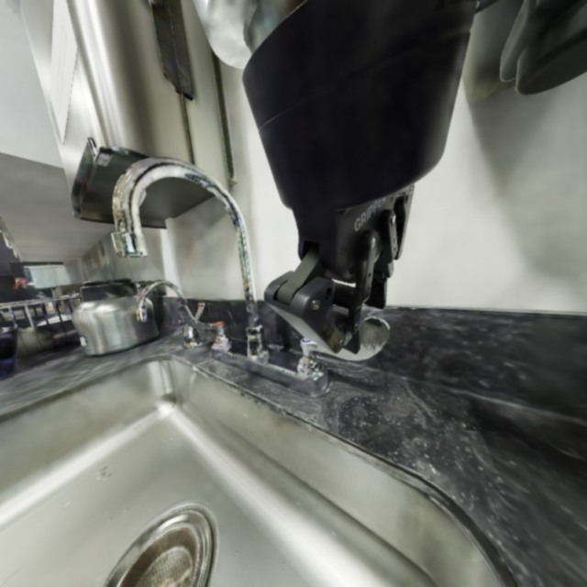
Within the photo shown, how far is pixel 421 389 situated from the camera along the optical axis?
21.4 centimetres

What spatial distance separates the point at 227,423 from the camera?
11.61 inches

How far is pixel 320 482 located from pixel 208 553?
151 millimetres

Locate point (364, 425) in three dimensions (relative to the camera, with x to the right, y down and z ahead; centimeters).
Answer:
(7.3, 13.5, 17.5)

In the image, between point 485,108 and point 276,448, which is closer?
point 485,108

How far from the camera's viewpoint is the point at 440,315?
0.645 ft

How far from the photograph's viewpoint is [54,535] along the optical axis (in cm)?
21.7

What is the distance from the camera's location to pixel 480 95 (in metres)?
0.161

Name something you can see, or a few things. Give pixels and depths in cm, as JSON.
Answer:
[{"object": "silver container", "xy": [106, 331], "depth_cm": 40.2}, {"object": "dish rack", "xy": [60, 331], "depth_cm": 48.9}]

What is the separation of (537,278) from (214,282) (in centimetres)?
54.8

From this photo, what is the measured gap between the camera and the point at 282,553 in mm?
187

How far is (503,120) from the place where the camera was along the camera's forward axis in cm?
15.9

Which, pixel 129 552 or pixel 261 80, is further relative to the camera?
pixel 129 552

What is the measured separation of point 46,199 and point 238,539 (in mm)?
998

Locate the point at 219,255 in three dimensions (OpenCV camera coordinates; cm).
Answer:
(-18.8, -9.7, 43.5)

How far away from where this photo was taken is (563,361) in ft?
0.505

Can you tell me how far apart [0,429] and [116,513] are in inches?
8.08

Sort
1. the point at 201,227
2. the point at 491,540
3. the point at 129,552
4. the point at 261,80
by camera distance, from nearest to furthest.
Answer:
the point at 261,80, the point at 491,540, the point at 129,552, the point at 201,227
